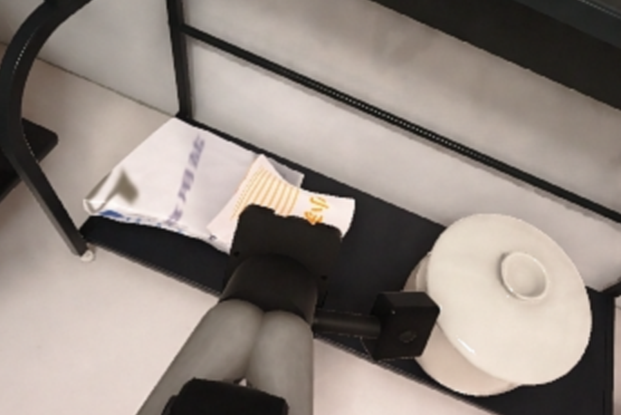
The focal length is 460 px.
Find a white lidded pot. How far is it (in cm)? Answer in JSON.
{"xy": [545, 332], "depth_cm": 33.7}
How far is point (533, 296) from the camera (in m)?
0.33
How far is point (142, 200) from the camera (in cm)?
37.7
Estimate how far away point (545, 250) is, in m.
0.38
